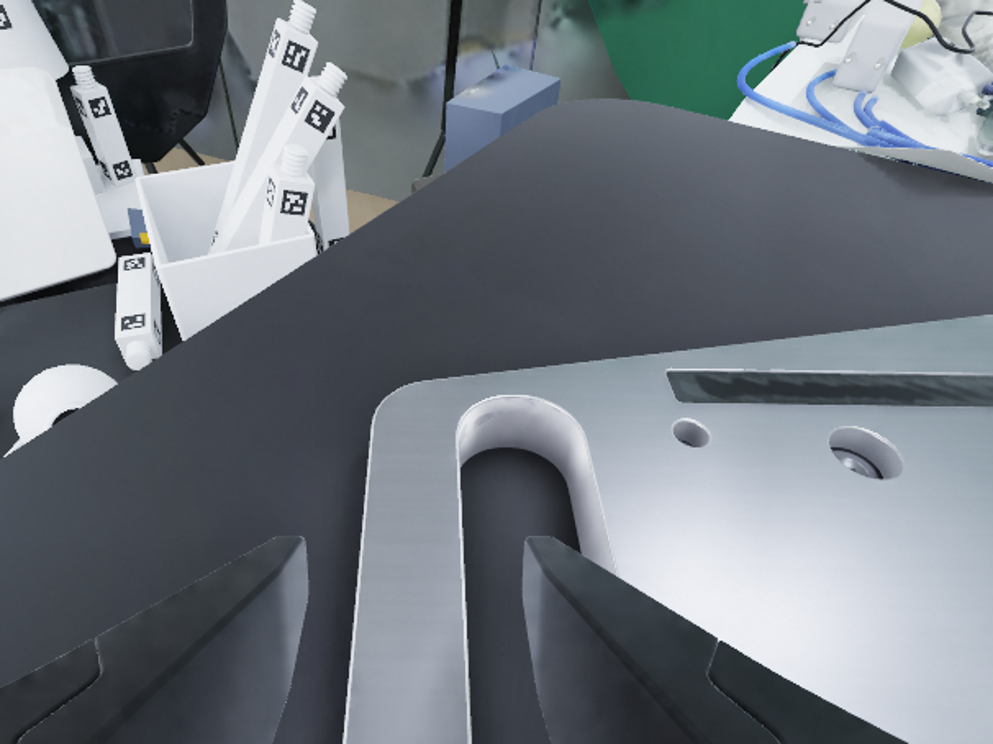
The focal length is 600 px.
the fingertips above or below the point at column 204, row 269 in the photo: Below
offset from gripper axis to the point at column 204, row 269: Left 178 mm, up 26 mm
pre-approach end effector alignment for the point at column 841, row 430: Right 99 mm, up 5 mm
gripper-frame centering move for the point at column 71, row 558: Left 79 mm, down 21 mm
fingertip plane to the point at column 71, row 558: 41 mm
